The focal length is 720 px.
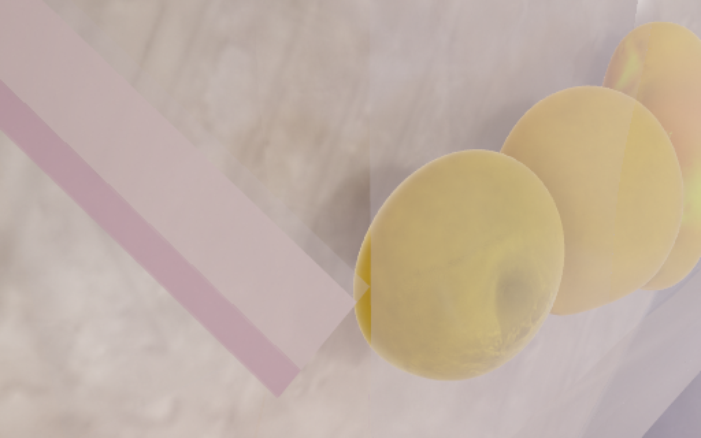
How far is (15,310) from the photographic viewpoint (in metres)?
0.185

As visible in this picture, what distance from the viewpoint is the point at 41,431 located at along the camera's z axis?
0.197 m

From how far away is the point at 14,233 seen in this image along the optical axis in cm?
18.0

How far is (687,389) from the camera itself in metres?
0.483

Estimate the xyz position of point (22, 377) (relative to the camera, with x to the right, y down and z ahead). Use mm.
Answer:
(-87, 42, 190)

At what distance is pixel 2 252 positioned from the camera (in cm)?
17.9

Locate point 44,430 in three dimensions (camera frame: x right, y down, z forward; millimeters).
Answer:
(-84, 58, 198)

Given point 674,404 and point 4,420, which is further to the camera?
point 674,404

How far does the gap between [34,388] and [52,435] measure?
0.054ft

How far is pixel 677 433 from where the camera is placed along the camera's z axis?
0.472 meters

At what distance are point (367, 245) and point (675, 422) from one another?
0.364 metres

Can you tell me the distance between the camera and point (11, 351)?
186 mm

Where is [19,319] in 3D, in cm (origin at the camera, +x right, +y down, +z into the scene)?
(-8.6, 2.6, 18.6)

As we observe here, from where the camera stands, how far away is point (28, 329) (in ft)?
0.617

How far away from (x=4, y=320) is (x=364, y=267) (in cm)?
9.6

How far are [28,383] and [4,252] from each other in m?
0.038

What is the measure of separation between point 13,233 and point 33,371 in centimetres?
3.9

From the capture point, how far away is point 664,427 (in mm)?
478

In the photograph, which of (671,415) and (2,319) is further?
(671,415)

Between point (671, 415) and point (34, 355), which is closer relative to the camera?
point (34, 355)
